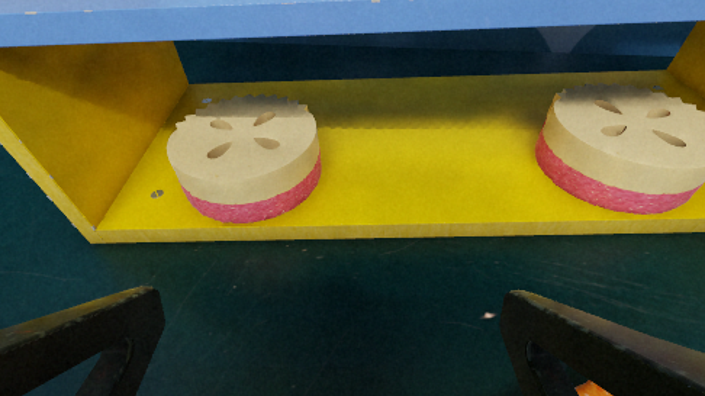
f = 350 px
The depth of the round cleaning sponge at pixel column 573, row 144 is 225 millimetres.
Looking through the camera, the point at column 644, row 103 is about 246 millimetres away.
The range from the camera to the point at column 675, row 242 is 228 millimetres.
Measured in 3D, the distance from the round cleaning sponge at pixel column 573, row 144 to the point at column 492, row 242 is 80 millimetres.
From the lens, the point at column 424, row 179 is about 254 millimetres away.
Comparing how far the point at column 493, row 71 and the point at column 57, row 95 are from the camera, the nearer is the point at column 57, row 95.
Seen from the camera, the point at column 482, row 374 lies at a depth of 175 millimetres.
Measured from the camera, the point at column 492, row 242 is 231 millimetres away.
